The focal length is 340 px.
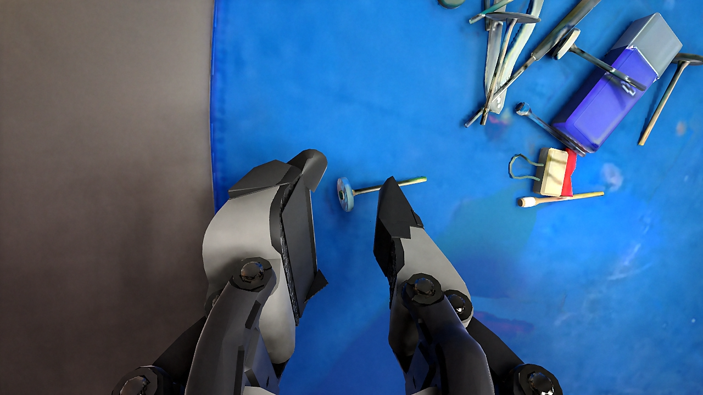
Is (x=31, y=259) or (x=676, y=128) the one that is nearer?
(x=31, y=259)

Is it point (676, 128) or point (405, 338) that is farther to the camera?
point (676, 128)

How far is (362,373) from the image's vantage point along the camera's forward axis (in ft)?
0.56

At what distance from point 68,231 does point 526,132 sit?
203mm

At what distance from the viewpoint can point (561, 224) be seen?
6.73 inches

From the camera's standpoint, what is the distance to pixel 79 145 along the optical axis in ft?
0.43

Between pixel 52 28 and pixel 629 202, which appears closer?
pixel 52 28

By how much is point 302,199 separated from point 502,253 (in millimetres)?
116

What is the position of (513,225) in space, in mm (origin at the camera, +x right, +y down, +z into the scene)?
(80, 14, 167)

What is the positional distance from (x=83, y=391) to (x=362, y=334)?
0.423 ft

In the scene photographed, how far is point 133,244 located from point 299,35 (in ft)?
0.36

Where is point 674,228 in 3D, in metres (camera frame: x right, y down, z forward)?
(0.175, 0.017, 0.183)

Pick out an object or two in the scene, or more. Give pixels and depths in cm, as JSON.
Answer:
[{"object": "dark wheel bur", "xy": [686, 61], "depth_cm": 15.4}, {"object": "light blue bur", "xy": [345, 191], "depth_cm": 13.7}, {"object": "cream binder clip", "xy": [547, 172], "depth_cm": 15.6}, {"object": "white wheel bur", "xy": [560, 51], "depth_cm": 14.2}]

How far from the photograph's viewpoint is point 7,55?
4.85 inches

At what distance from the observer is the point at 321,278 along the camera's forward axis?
5.08 inches

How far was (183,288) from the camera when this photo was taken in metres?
0.15

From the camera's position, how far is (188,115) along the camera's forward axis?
0.14m

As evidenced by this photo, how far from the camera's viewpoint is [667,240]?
184mm
